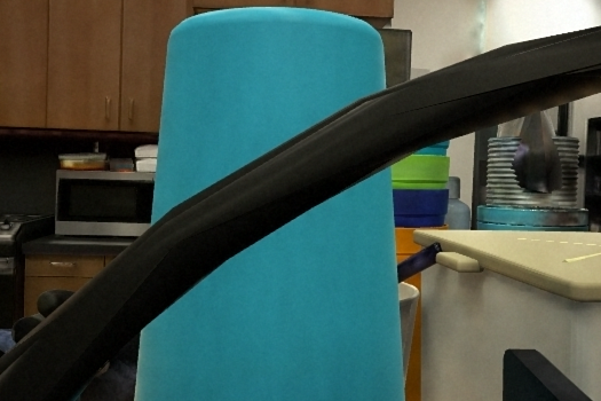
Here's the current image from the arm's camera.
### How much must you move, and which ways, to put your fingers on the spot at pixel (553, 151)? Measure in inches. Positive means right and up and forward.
8.8, 1.2, 15.3

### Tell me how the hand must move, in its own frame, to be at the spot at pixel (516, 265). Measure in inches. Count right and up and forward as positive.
3.2, 0.2, 3.4

